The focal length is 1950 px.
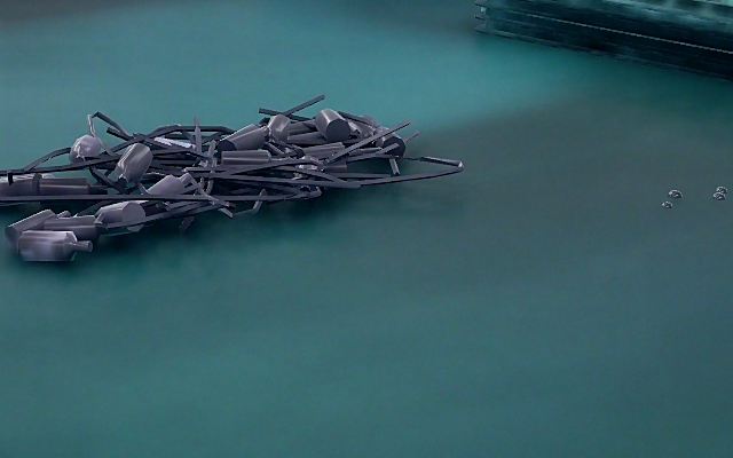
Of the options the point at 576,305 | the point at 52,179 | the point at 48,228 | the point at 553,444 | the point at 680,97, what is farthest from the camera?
the point at 680,97

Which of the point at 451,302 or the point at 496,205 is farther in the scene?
the point at 496,205

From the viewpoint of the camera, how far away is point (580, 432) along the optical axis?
0.917ft

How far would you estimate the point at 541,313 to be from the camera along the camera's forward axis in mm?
326

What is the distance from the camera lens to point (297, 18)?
0.551 m

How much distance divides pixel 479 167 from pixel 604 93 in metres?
0.073

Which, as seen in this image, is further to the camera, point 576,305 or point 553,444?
point 576,305

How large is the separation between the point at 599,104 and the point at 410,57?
6.5 cm

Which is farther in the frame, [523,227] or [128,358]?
[523,227]

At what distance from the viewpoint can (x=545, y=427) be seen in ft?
0.922

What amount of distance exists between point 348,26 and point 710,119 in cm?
13.0

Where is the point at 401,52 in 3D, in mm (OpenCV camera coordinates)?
(9, -46, 512)

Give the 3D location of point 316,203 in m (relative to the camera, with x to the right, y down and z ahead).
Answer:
(-0.010, -0.005, 0.384)

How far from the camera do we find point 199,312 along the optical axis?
0.326 meters

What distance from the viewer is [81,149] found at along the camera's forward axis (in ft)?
1.266

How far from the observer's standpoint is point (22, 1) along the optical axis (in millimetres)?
574

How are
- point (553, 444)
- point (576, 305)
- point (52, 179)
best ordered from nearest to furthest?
point (553, 444) < point (576, 305) < point (52, 179)

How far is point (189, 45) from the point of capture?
0.519 meters

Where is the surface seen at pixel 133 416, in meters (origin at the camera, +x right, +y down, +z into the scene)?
(-0.034, 0.027, 0.285)

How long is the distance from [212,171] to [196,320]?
0.064m

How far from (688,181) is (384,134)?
64mm

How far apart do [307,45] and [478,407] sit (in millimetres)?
245

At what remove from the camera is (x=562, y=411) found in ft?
0.940
